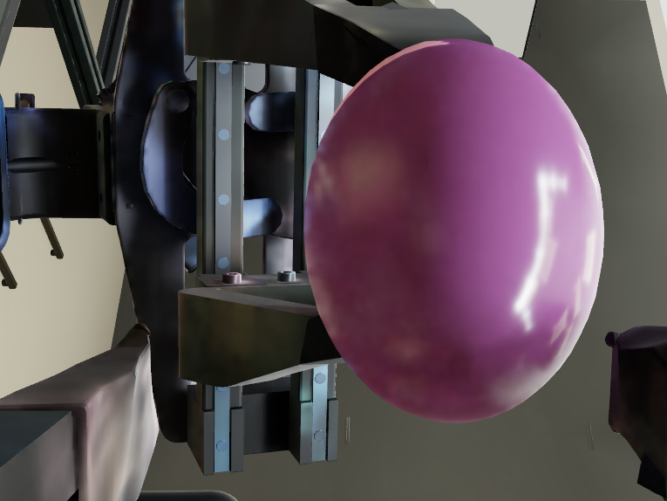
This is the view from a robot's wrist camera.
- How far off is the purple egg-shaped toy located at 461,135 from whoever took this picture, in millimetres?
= 111
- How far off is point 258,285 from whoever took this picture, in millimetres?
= 210
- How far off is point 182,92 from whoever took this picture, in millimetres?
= 224
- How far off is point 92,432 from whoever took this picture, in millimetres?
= 93
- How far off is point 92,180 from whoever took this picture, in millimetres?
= 247
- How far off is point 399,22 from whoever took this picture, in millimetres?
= 151
